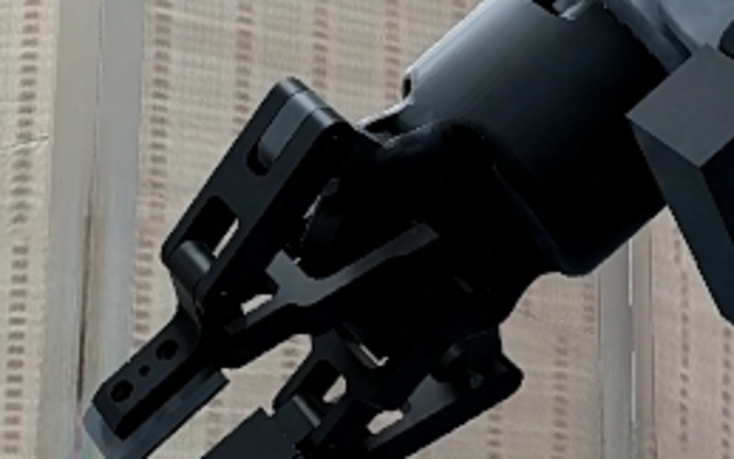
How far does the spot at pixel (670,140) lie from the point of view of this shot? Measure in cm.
35.1cm
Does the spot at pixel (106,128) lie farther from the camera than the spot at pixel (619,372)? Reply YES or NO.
NO
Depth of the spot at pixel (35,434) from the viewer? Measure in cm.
104.9cm
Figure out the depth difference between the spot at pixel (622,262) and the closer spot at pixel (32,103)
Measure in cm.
25.1cm
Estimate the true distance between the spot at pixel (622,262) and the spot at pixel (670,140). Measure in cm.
100.4cm
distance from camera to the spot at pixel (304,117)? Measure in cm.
37.2cm
